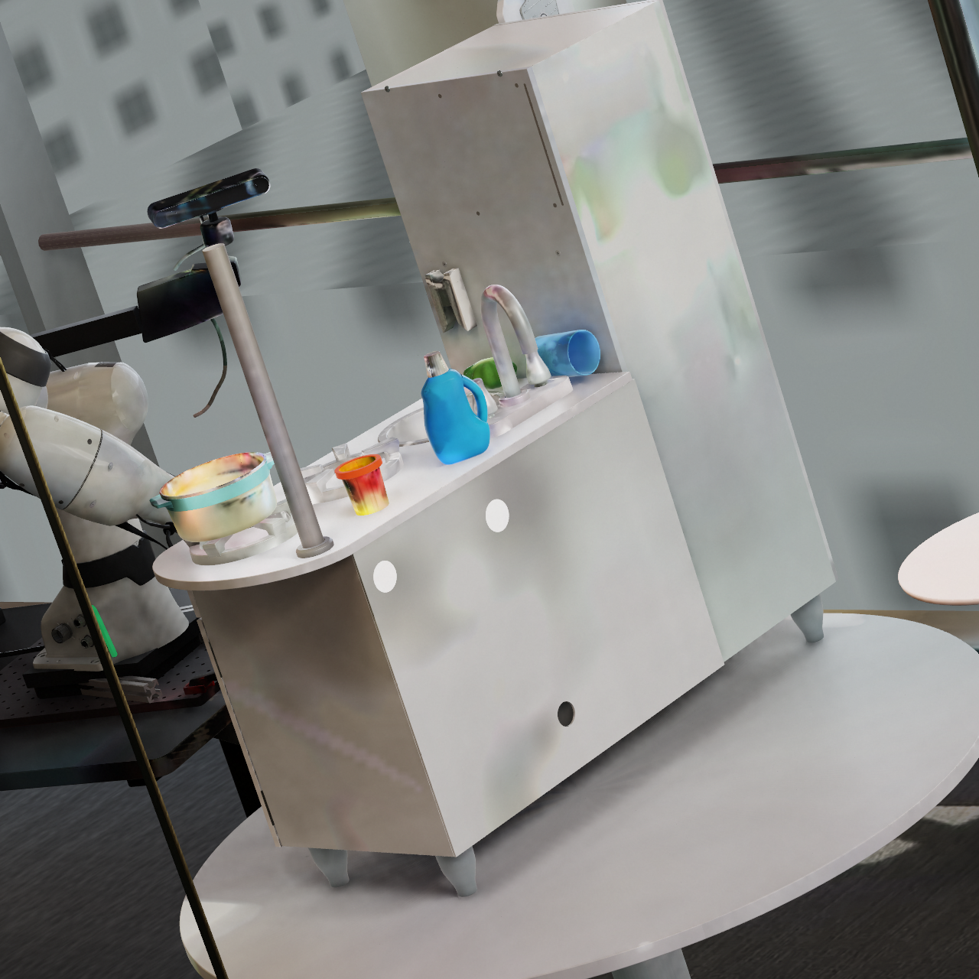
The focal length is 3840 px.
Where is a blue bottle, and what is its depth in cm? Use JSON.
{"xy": [461, 432], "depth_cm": 434.6}
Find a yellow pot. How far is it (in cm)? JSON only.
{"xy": [203, 515], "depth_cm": 425.0}
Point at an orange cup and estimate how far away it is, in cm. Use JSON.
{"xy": [366, 491], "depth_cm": 426.1}
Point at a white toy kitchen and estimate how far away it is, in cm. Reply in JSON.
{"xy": [453, 728], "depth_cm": 428.8}
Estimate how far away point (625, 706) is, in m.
4.49
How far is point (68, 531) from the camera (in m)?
5.07
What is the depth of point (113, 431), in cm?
500.9
